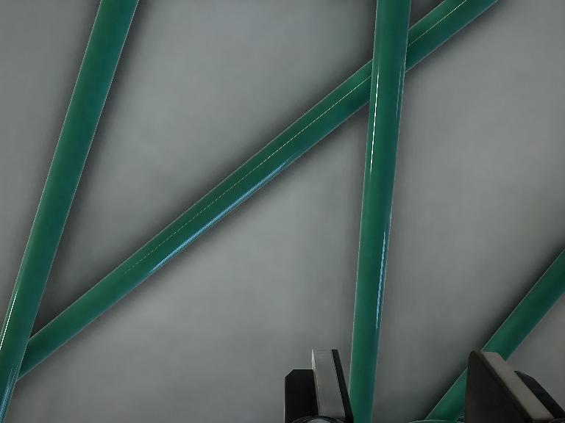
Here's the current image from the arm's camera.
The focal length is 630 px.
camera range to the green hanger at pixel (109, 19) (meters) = 0.15
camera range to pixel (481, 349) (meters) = 0.21
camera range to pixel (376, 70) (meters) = 0.15
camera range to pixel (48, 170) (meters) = 0.18
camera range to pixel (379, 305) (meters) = 0.18
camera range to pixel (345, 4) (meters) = 0.16
